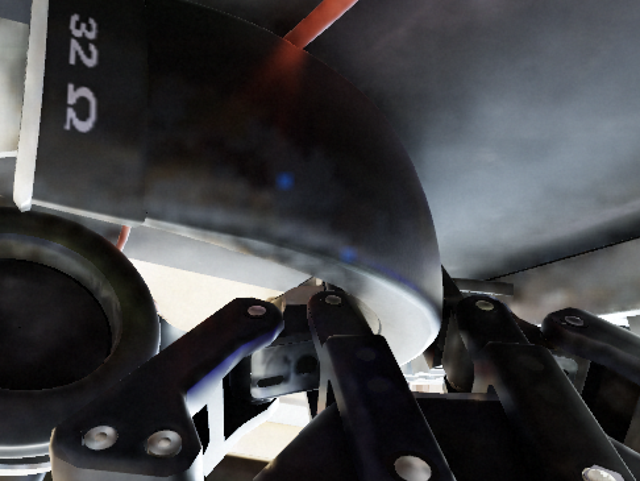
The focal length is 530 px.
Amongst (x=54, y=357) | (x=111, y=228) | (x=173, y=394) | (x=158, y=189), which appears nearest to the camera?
(x=158, y=189)

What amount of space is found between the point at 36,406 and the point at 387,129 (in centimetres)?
14.6

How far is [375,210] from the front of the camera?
90 mm

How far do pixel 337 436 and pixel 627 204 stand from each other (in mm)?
110

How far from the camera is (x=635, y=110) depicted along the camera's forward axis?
0.113m

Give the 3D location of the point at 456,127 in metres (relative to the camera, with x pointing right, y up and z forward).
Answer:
(0.030, 0.026, 0.125)

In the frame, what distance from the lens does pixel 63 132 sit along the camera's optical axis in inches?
2.42

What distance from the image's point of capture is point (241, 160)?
0.072 metres

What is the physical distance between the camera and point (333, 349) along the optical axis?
100mm

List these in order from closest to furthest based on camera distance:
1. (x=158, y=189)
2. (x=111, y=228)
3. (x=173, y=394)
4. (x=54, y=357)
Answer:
1. (x=158, y=189)
2. (x=173, y=394)
3. (x=54, y=357)
4. (x=111, y=228)

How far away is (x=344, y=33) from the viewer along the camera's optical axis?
99mm

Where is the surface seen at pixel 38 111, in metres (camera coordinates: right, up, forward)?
(-0.034, 0.015, 0.061)

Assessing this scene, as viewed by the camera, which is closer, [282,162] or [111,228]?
[282,162]

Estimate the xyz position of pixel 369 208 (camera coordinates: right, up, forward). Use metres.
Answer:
(0.008, 0.005, 0.089)

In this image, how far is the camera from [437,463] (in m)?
0.075

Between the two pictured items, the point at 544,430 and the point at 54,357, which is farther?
the point at 54,357

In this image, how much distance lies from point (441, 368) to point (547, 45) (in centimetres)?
8.3

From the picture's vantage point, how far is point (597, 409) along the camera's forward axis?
5.11 inches

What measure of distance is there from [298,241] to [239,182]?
0.012 meters

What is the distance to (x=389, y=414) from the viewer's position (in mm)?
84

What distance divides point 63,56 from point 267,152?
29mm

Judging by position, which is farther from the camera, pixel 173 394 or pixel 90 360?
pixel 90 360

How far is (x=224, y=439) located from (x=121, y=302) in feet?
0.381
